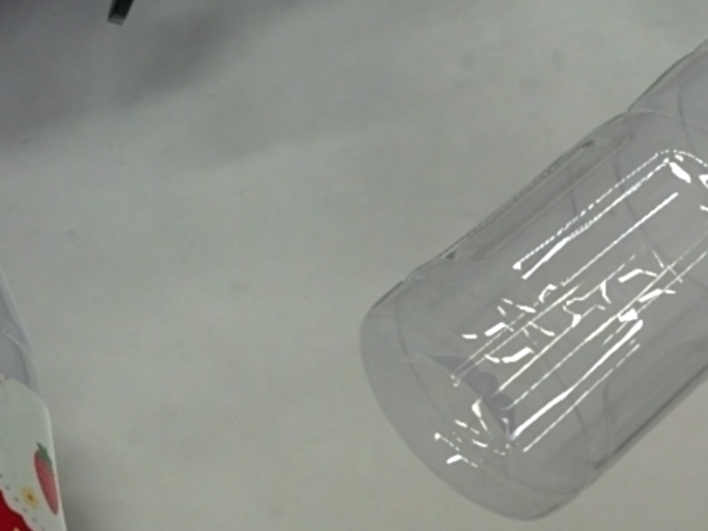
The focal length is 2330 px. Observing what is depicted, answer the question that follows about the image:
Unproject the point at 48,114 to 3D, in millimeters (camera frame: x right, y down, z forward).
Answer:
(-80, -40, 620)

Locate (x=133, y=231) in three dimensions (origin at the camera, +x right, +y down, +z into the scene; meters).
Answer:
(-0.056, -0.009, 0.603)

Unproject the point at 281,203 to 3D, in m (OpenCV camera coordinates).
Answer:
(-0.019, -0.016, 0.612)

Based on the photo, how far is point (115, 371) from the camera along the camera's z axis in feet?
1.90

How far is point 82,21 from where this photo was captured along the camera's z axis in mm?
638

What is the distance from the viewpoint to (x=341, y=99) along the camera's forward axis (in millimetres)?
632

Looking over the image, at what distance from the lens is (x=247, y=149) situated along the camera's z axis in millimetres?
620

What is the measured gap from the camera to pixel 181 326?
0.59 m

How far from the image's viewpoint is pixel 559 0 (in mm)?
658

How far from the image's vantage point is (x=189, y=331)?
58.8cm

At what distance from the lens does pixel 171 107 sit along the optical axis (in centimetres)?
62.5

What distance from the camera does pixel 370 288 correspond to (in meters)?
0.60
